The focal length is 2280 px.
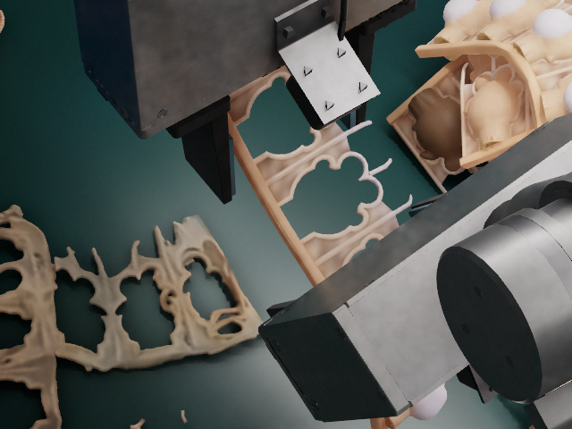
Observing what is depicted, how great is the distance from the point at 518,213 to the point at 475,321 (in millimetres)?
34

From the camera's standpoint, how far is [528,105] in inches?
45.38

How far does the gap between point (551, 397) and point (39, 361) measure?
1.747 ft

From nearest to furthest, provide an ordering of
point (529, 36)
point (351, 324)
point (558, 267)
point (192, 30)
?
point (558, 267)
point (351, 324)
point (192, 30)
point (529, 36)

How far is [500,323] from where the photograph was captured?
653mm

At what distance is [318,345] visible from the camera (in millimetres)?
820

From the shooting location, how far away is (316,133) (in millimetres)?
965

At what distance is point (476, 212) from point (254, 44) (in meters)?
0.122

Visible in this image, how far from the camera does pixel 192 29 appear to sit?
33.37 inches

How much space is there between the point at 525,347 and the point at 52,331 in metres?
0.548

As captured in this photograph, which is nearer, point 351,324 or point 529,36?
point 351,324

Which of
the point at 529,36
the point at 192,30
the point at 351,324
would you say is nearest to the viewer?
the point at 351,324

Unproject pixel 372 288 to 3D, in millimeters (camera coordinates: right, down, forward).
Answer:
(30, 26, 796)

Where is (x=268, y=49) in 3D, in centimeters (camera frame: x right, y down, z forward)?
(-0.7, -6.4, 88.7)

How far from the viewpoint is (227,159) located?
93.6cm

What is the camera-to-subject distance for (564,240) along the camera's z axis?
652 millimetres

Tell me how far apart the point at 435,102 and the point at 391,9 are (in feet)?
0.912

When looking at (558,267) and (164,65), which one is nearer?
(558,267)

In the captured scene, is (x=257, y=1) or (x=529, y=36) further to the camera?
(x=529, y=36)

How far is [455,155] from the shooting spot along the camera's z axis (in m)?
1.196

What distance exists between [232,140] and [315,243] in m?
0.061

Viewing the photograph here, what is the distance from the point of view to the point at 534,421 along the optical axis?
0.662 metres

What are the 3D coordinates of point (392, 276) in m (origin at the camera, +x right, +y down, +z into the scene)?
(0.037, 0.022, 0.799)
